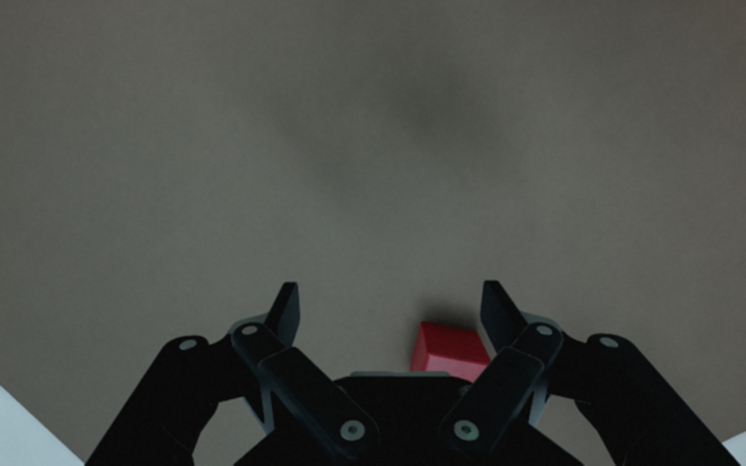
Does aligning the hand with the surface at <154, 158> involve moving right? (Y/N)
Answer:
N.
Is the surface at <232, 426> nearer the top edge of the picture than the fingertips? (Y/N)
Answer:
N.
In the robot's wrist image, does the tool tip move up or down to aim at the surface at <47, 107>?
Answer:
Up.
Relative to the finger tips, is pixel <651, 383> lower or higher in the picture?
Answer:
Lower.
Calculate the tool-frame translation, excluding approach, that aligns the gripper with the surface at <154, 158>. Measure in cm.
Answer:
18 centimetres left, then 4 centimetres up.
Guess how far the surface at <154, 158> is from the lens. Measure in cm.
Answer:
28 centimetres.
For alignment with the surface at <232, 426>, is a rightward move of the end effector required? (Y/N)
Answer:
N.
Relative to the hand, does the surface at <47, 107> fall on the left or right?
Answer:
Left.
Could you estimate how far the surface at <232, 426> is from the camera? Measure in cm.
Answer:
34 centimetres.
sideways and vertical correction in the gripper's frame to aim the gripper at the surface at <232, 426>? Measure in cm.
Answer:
14 centimetres left, then 20 centimetres down.
